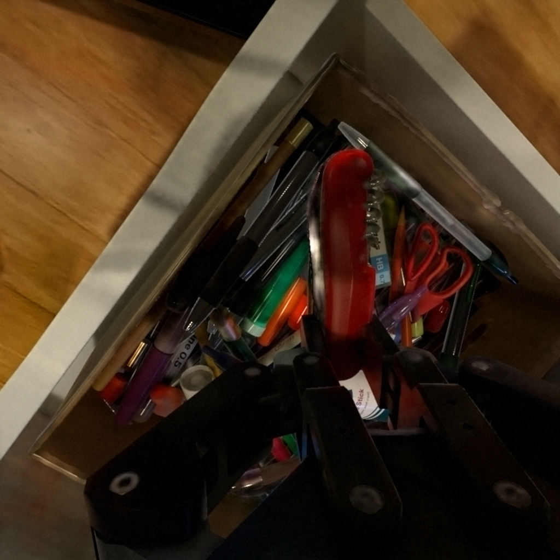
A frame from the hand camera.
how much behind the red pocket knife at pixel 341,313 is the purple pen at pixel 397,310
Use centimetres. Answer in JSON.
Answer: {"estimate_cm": 9.0}
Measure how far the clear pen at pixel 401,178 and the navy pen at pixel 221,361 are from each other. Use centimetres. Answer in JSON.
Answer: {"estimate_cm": 13.6}
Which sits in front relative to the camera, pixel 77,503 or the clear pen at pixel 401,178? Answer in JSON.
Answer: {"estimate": "clear pen at pixel 401,178"}
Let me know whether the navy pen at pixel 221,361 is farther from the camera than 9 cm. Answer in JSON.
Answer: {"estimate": true}
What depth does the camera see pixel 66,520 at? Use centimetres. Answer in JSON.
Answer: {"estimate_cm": 23.2}
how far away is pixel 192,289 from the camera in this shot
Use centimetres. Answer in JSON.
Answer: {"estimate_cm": 19.7}
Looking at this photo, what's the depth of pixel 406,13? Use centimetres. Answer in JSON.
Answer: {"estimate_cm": 15.8}
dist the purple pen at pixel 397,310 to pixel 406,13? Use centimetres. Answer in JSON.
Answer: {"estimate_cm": 15.3}
